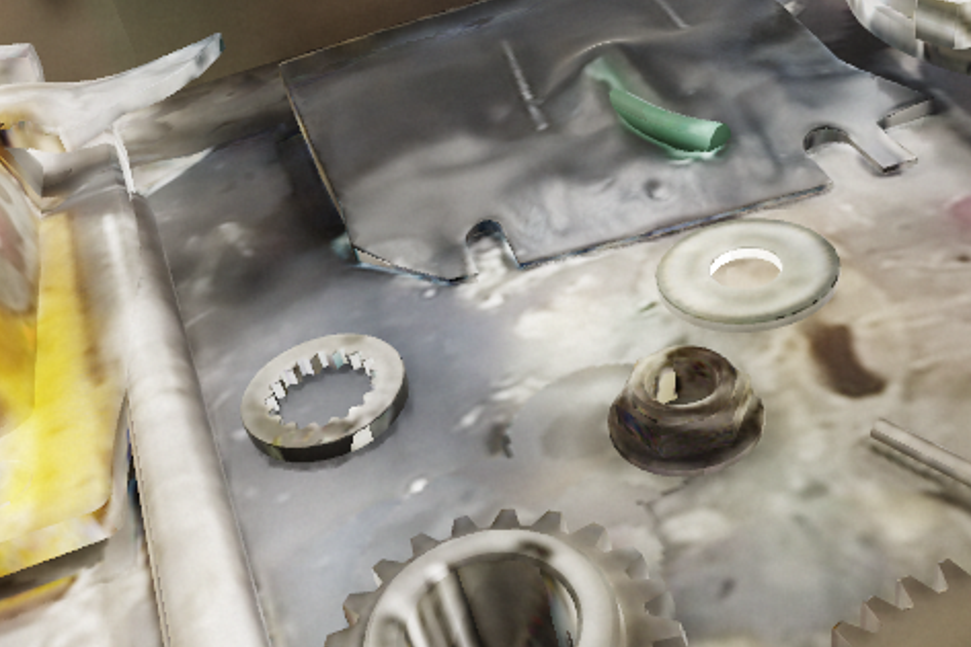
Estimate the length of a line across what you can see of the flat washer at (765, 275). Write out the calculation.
Actual size ≈ 2.9 cm
Endpoints: (654, 275), (839, 275)
Size in the image = 839 − 654 = 185 px
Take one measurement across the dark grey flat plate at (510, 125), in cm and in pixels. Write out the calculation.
Actual size ≈ 10.6 cm
Endpoints: (322, 178), (818, 40)
Size in the image = √((818 − 322)² + (178 − 40)²) = 515 px
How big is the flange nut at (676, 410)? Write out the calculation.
Actual size ≈ 2.2 cm
Endpoints: (609, 410), (763, 410)
Size in the image = 763 − 609 = 154 px
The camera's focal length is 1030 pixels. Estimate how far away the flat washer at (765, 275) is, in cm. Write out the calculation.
Distance from the camera = focal length × actual size ÷ size in the image = 1030 × 2.9 ÷ 185 = 16.1 cm
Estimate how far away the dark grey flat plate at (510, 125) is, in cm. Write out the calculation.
Distance from the camera = focal length × actual size ÷ size in the image = 1030 × 10.6 ÷ 515 = 21.2 cm
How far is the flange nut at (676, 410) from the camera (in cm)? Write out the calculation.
Distance from the camera = focal length × actual size ÷ size in the image = 1030 × 2.2 ÷ 154 = 14.7 cm
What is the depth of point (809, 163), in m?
0.187
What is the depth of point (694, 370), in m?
0.149
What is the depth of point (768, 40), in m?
0.214
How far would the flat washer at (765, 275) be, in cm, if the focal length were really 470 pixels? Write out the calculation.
Distance from the camera = focal length × actual size ÷ size in the image = 470 × 2.9 ÷ 185 = 7.4 cm
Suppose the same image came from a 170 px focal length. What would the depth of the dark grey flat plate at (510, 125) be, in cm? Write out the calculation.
Distance from the camera = focal length × actual size ÷ size in the image = 170 × 10.6 ÷ 515 = 3.5 cm
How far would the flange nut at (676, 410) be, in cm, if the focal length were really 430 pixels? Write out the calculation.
Distance from the camera = focal length × actual size ÷ size in the image = 430 × 2.2 ÷ 154 = 6.1 cm
